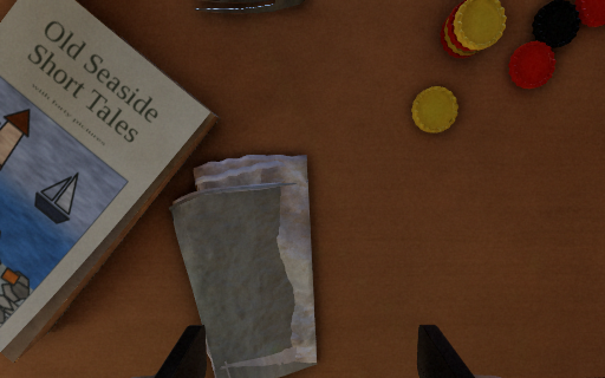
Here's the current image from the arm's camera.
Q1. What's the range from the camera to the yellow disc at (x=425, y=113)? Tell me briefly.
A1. It's roughly 9.2 in from the lens.

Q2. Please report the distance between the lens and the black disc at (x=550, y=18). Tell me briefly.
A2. It's 9.1 in away.

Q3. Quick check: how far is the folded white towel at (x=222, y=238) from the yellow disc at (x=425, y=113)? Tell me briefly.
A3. Best guess: 6.6 in.

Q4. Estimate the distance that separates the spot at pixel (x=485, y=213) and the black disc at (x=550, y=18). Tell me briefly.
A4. It comes to 5.7 in.

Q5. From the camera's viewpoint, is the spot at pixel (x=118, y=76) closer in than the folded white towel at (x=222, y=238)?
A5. Yes.

